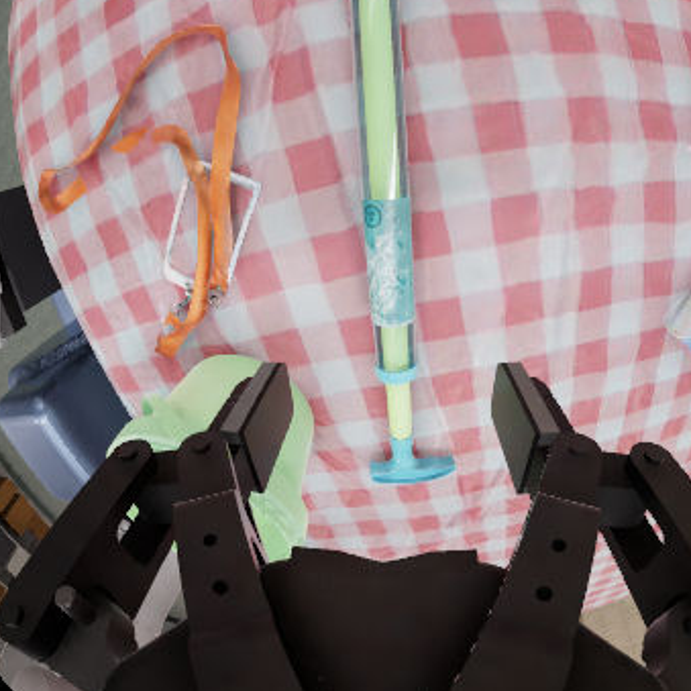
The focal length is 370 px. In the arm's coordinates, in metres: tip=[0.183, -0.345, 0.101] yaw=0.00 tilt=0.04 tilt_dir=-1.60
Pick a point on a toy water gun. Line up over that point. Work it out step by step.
Toy water gun: pixel (374, 1)
Where the gripper would land: (395, 278)
Gap right in the picture: about -0.011 m
Gap up in the picture: about 0.161 m
Picture right, in the arm's axes = (cos(yaw), sin(yaw)) = (cos(0.00), sin(0.00)) = (1.000, 0.000)
Picture up, in the arm's axes = (-sin(yaw), cos(yaw)) = (0.000, 1.000)
Move = gap right * picture right + gap up * picture up = -0.011 * (1.000, 0.000) + 0.161 * (0.000, 1.000) = (-0.011, 0.161) m
New position = tip + move = (0.183, -0.345) + (-0.011, 0.161) = (0.172, -0.184) m
Length of the move = sqrt((-0.011)^2 + 0.161^2) = 0.161 m
Already lined up (within 0.02 m)? 0.161 >= 0.02, so no
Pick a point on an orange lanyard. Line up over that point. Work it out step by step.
Orange lanyard: pixel (217, 221)
Where the gripper would land: (395, 278)
Gap right in the picture: about -0.119 m
Gap up in the picture: about 0.036 m
Picture right, in the arm's axes = (cos(yaw), sin(yaw)) = (cos(0.00), sin(0.00)) = (1.000, 0.000)
Picture up, in the arm's axes = (-sin(yaw), cos(yaw)) = (0.000, 1.000)
Move = gap right * picture right + gap up * picture up = -0.119 * (1.000, 0.000) + 0.036 * (0.000, 1.000) = (-0.119, 0.036) m
New position = tip + move = (0.183, -0.345) + (-0.119, 0.036) = (0.064, -0.309) m
Length of the move = sqrt((-0.119)^2 + 0.036^2) = 0.124 m
Already lined up (within 0.02 m)? 0.124 >= 0.02, so no
